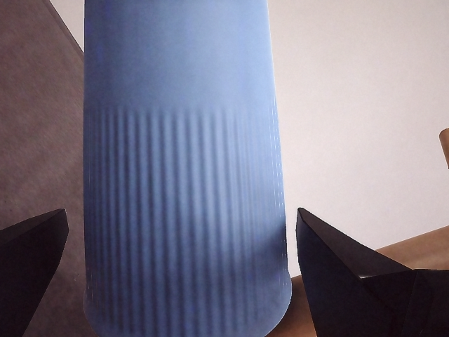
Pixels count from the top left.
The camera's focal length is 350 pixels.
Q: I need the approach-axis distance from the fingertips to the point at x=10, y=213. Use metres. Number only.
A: 0.153
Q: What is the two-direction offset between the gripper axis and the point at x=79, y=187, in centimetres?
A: left by 15.4, then down by 10.7
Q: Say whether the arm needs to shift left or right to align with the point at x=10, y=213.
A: left
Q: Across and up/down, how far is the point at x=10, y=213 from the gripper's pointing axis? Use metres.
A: left by 0.172, then down by 0.084
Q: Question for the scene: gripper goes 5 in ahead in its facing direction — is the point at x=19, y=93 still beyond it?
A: yes
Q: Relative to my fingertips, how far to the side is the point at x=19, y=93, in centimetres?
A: left by 20.5
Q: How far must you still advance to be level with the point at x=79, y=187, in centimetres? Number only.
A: 25.5
